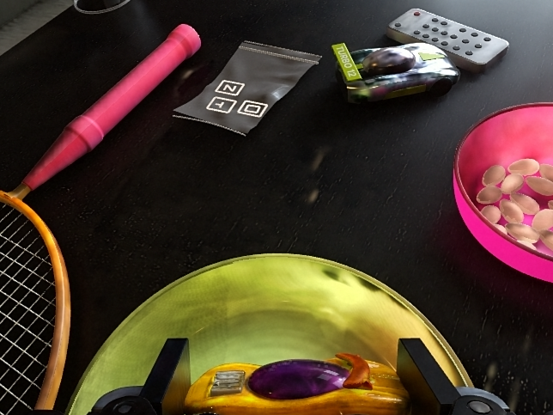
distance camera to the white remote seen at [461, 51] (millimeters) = 387
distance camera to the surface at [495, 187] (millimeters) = 291
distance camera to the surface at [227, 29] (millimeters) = 469
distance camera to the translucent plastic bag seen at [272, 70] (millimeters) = 412
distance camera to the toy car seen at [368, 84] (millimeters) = 351
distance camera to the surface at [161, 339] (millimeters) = 248
